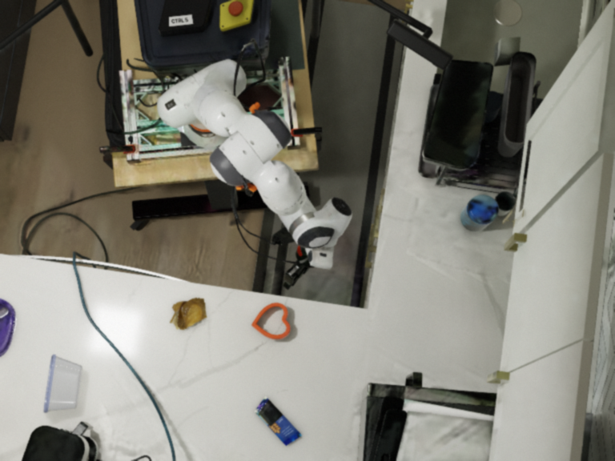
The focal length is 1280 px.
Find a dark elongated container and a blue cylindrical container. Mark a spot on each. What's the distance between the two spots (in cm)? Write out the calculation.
Dark elongated container: at (522, 86), depth ≈ 360.5 cm
Blue cylindrical container: at (478, 212), depth ≈ 344.8 cm
Difference in the image plane ≈ 38.4 cm
Depth difference = 360.5 - 344.8 = 15.7 cm
Distance = sqrt(difference in the image plane^2 + depth difference^2) = sqrt(38.4^2 + 15.7^2) = 41.5 cm
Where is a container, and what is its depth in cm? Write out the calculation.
Pixel: (62, 375)
Edges: (62, 409), (69, 361)
Size in pixels = sqrt((69 - 62)^2 + (409 - 361)^2) = 49 px
Physical size ≈ 12.9 cm
Distance = focal length * physical size / size in pixels = 1280 * 12.9 / 49 = 337.0 cm
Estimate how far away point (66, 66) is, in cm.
459.9
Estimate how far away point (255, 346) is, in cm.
350.9
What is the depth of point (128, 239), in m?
4.486
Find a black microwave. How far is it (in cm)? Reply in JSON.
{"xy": [454, 399], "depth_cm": 315.9}
